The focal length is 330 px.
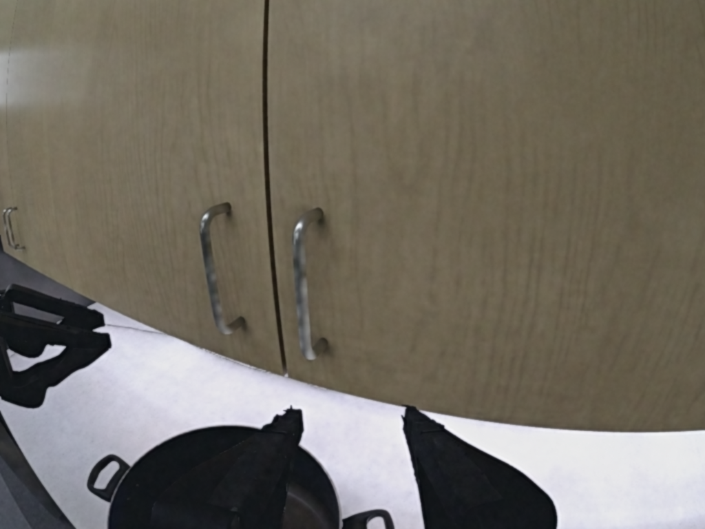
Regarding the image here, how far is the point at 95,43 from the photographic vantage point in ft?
0.806

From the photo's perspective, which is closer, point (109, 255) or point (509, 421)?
point (509, 421)

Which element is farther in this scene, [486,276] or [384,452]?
[384,452]

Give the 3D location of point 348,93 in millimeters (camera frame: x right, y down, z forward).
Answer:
(-2, -103, 182)

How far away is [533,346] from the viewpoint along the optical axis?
0.625 feet

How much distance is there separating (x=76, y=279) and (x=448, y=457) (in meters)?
0.579

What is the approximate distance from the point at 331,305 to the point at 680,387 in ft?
0.934

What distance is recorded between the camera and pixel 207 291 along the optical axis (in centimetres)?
28.0

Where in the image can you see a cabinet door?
[27, 113]

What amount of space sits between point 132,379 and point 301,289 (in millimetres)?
784

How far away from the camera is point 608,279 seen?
0.159 meters

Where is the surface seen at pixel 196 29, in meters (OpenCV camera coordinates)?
(-0.125, -0.189, 0.200)

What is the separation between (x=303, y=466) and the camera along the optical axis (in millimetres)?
418

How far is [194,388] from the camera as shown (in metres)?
0.695

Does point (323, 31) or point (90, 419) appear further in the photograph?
point (90, 419)

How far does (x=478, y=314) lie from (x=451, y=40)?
0.165 metres

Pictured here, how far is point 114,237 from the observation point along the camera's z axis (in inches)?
12.59

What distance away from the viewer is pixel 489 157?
16.6cm
